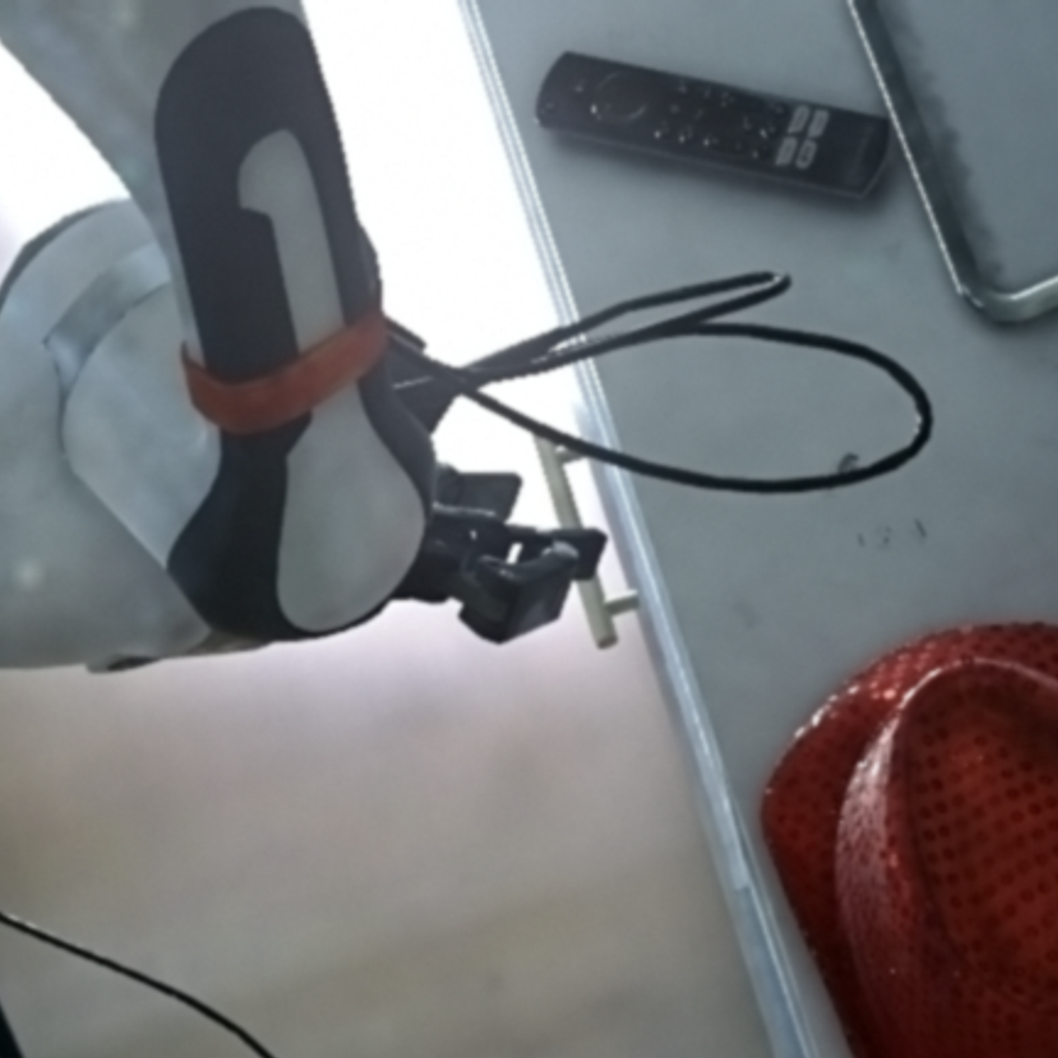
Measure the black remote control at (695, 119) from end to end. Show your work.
Physical size ≈ 15.5 cm
Edges: (541, 86), (883, 160)
Size in the image = √((883 − 541)² + (160 − 86)²) = 350 px
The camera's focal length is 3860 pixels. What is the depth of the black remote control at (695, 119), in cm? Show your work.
Distance from the camera = focal length × physical size ÷ size in the image = 3860 × 15.5 ÷ 350 = 170.9 cm
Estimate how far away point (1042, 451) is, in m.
1.576
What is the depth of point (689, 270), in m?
1.647
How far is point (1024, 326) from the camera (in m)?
1.602
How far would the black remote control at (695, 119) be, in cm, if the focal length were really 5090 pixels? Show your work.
Distance from the camera = focal length × physical size ÷ size in the image = 5090 × 15.5 ÷ 350 = 225.4 cm
